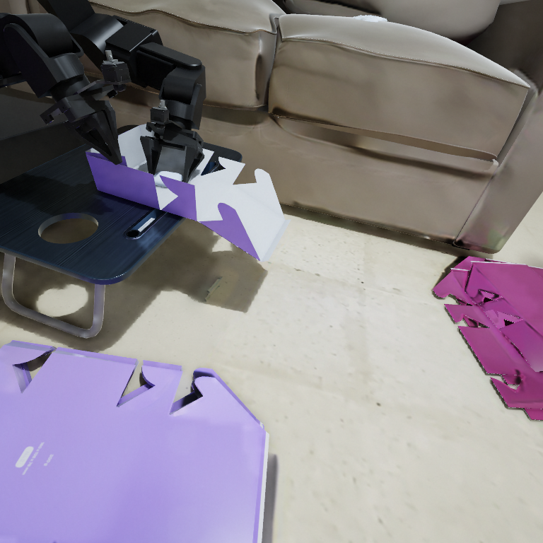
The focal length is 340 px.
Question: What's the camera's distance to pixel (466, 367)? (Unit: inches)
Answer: 27.8 inches.

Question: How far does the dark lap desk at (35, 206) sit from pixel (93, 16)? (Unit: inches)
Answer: 20.1 inches.

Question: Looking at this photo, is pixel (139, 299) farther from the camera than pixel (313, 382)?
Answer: Yep.

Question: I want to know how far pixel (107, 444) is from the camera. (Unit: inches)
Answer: 17.9 inches.

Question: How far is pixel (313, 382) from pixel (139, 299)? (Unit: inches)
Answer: 15.5 inches.

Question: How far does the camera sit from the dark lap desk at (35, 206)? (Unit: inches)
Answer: 23.3 inches.

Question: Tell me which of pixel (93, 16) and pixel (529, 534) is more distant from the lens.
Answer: Pixel (93, 16).

